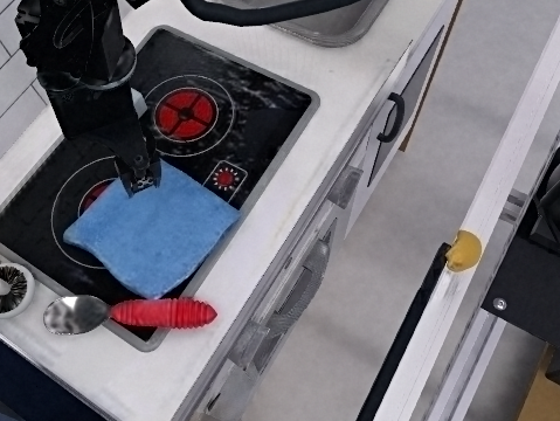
<question>does the surface at 551,262 sit further than 0.3 m away from the lens
True or false?</question>
<answer>True.</answer>
<question>Which is the far one, the surface at 392,289 or the blue cloth at 133,250?</question>
<answer>The surface at 392,289.</answer>
<question>Which has more distance from the camera: the metal utensil at 74,316 or the oven door at 322,254?</question>
<answer>The oven door.</answer>
<question>Distance of the surface at 196,136 from the lens in meters?</question>
<answer>0.486 m.</answer>
<question>Which is closer: the surface at 207,154, the surface at 180,390?</question>
<answer>The surface at 180,390.</answer>
<question>Where along the depth axis is the surface at 56,94, counting from the camera in meters?</question>
<answer>0.280 m.</answer>
<question>Distance of the surface at 111,397 from the lens in meters?</question>
<answer>0.398 m.</answer>
<question>Please compute the straight-line distance between the blue cloth at 133,250 and the oven door at 322,254. (Unit: meters)</question>
<answer>0.236 m.</answer>
